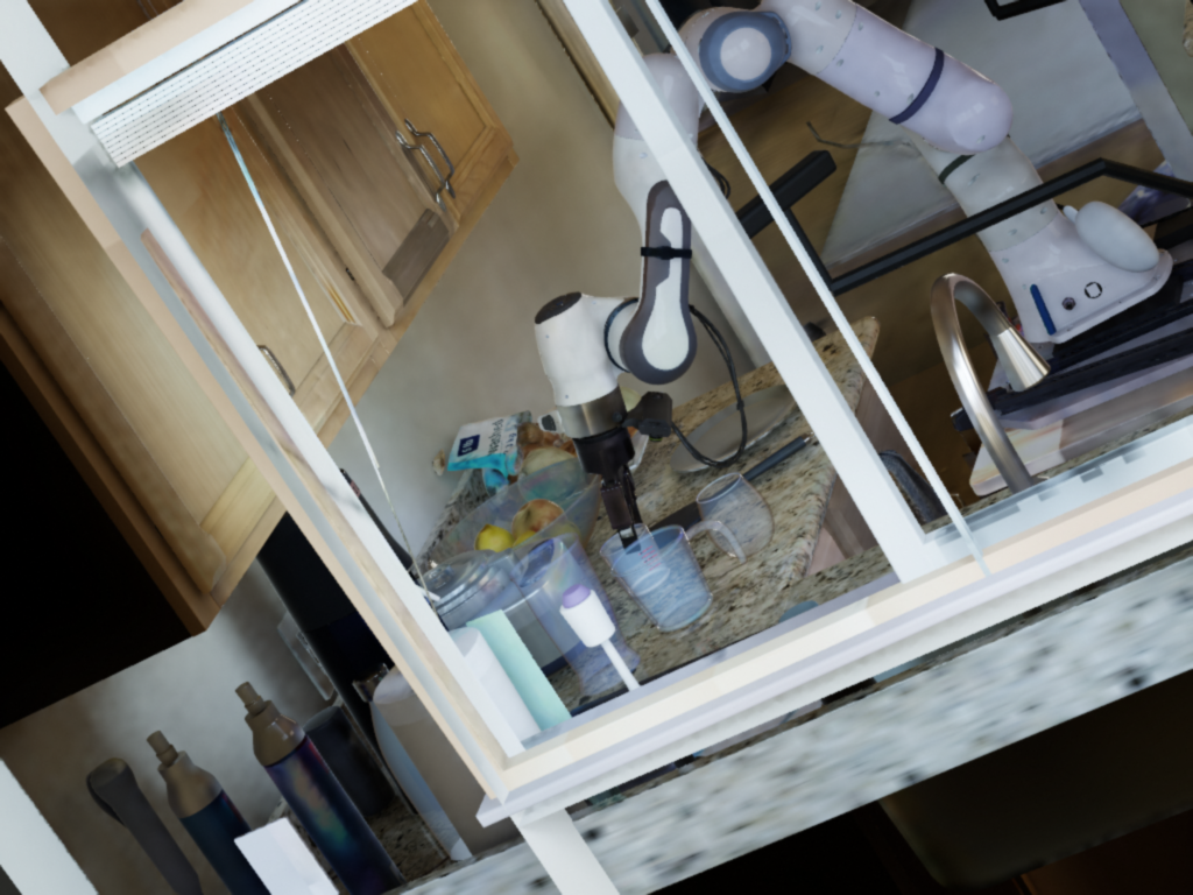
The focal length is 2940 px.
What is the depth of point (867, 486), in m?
2.85
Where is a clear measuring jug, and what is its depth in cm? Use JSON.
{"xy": [680, 598], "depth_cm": 376.2}
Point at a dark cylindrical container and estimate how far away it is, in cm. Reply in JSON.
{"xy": [333, 817], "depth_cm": 332.7}
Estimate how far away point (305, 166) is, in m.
3.77
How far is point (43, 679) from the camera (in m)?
3.22
